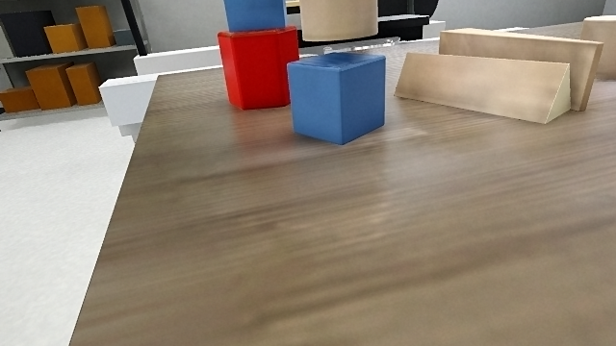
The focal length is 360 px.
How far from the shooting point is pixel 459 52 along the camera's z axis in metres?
0.206

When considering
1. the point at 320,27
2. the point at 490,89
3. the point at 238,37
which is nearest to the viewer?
the point at 320,27

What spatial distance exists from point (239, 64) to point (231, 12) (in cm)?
2.5

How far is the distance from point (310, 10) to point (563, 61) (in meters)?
0.111

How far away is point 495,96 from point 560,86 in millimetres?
24

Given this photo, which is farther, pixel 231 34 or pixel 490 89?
pixel 231 34

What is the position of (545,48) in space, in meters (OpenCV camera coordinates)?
(0.105, -0.055, 0.159)

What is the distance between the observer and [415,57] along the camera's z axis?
18.9 cm

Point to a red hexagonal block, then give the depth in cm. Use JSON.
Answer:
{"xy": [253, 84], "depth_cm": 18.9}

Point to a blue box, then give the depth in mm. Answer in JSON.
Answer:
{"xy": [345, 86], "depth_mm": 131}

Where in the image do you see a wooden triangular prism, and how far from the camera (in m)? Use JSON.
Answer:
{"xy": [480, 89], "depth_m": 0.162}

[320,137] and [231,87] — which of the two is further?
[231,87]

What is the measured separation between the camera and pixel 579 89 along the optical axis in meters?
0.149

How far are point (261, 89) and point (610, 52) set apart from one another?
18.4 cm

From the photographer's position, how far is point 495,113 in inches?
6.14

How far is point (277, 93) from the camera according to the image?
19.1cm

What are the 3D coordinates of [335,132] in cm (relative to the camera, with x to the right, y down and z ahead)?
(1.1, -1.6, 13.9)

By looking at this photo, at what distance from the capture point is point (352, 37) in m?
0.127

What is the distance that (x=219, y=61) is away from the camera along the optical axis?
1.811ft

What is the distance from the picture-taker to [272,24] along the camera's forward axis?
181mm
